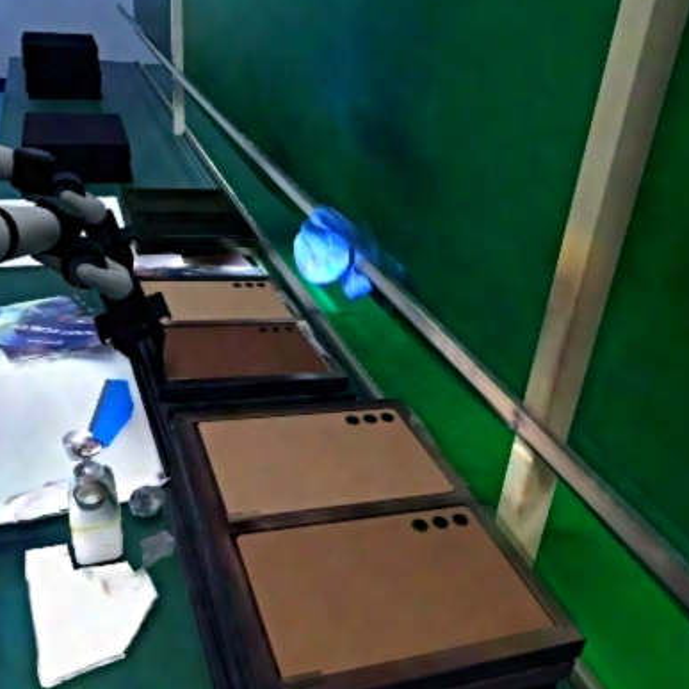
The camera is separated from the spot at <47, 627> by 81.9 cm.
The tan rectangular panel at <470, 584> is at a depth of 69.5 cm.
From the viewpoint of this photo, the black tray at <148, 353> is 111.1 cm away.
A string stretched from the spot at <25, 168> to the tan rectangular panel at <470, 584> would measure 90.9 cm.
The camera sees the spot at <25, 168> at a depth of 113.7 cm.
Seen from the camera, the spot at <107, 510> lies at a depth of 88.3 cm.
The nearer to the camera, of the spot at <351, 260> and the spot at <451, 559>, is the spot at <451, 559>.
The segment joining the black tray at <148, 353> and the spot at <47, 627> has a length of 42.4 cm.
